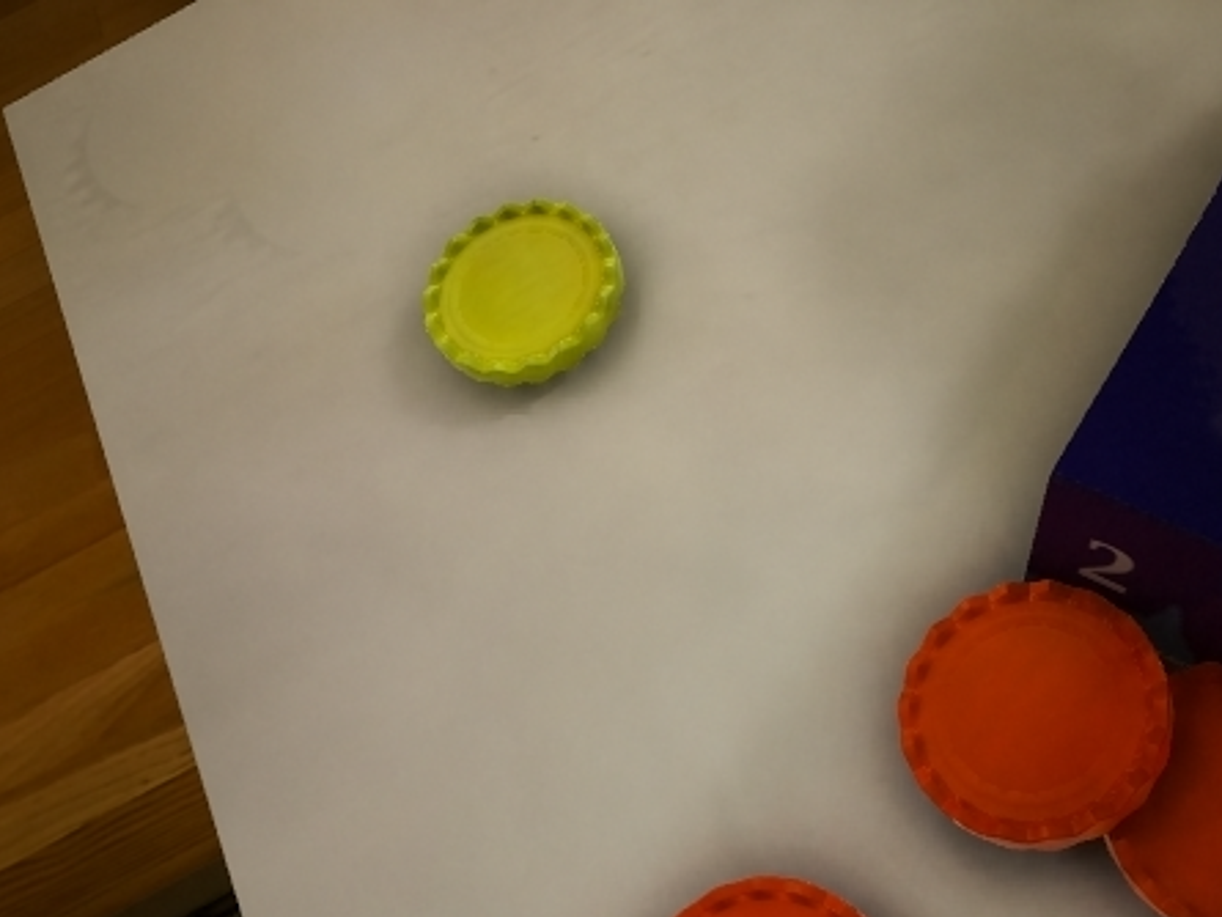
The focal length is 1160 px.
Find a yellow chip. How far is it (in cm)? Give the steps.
Location: (542, 289)
Edges: (434, 338), (614, 247)
Size in the image = √((614 − 434)² + (338 − 247)²) = 202 px
Physical size ≈ 3.2 cm
Distance from the camera = focal length × physical size ÷ size in the image = 1160 × 3.2 ÷ 202 = 18.4 cm
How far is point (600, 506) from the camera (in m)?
0.170
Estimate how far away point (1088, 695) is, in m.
0.136
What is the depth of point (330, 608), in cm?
17.2
